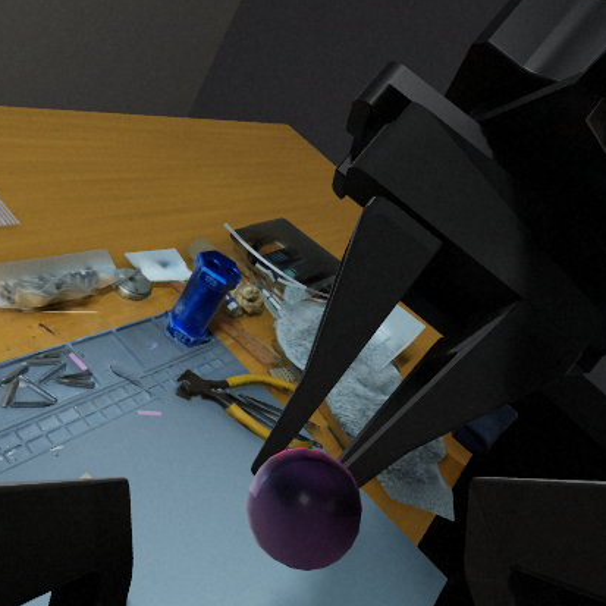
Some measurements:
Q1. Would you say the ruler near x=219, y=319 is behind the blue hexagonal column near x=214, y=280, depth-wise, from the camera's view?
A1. Yes.

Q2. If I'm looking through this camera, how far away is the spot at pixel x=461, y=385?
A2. Looks like 14.4 cm.

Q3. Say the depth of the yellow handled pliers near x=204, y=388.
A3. Its depth is about 47.2 cm.

